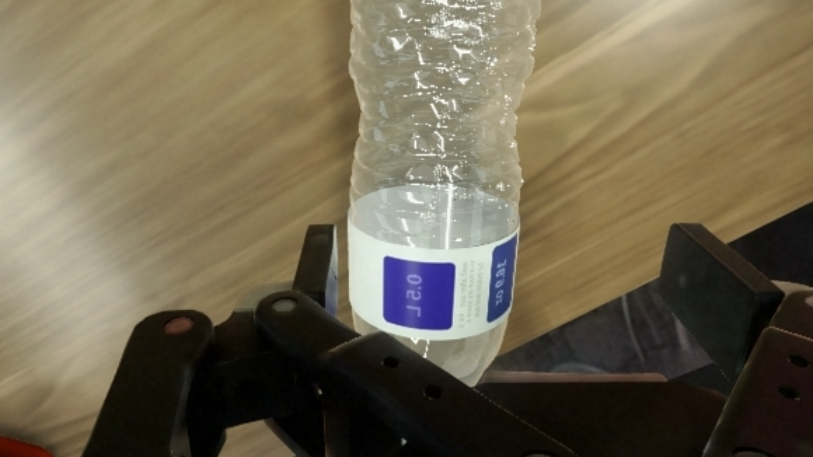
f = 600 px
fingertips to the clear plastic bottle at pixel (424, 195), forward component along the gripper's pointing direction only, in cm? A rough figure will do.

2 centimeters

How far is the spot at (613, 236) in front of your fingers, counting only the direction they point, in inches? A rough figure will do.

3 inches

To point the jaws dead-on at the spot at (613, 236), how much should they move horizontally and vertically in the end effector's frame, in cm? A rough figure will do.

7 centimeters right and 4 centimeters down

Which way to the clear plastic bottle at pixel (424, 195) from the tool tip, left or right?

left

